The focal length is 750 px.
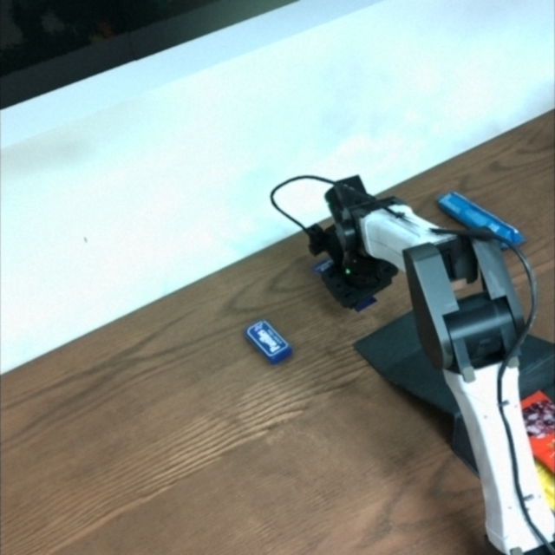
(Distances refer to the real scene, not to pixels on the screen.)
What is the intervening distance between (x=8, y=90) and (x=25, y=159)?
0.117 metres

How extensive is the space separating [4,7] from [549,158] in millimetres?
1044

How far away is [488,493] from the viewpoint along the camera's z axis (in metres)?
0.782

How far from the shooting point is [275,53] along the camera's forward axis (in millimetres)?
1191

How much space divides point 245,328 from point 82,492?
0.370 meters

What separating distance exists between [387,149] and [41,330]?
2.385 feet

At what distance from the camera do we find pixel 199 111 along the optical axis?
3.868 ft

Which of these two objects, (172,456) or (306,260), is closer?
(172,456)

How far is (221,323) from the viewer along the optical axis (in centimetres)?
127.6

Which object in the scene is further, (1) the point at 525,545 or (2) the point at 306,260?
(2) the point at 306,260

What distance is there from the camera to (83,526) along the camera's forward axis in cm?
103.3

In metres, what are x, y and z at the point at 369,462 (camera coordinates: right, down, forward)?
(0.131, 0.262, 1.060)

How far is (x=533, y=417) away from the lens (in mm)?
1029

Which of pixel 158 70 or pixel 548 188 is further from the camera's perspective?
pixel 548 188

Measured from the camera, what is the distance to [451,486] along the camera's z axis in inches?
40.25

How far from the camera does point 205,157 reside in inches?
48.77

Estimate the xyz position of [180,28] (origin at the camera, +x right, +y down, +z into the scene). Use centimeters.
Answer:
(-15.3, -39.5, 118.9)

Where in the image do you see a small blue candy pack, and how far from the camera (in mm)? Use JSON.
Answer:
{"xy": [264, 332], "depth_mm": 1223}
